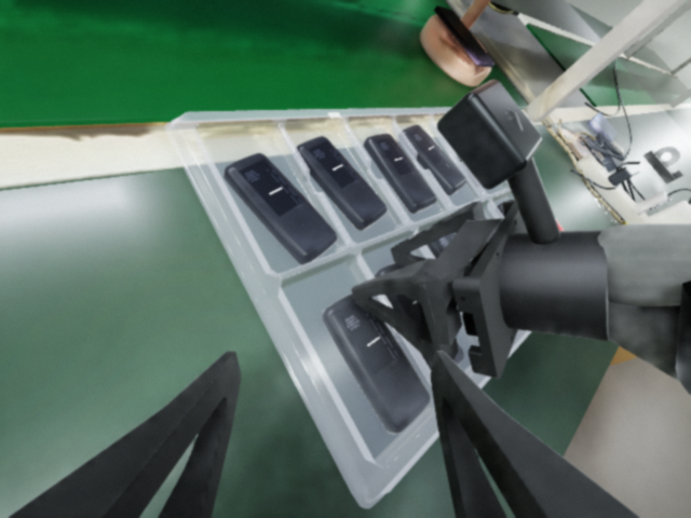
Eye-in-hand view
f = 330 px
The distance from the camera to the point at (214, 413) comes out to 108 mm.
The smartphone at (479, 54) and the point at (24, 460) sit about 784 mm from each other.
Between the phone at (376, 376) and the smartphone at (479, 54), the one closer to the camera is the phone.
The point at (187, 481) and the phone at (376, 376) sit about 174 mm from each other.
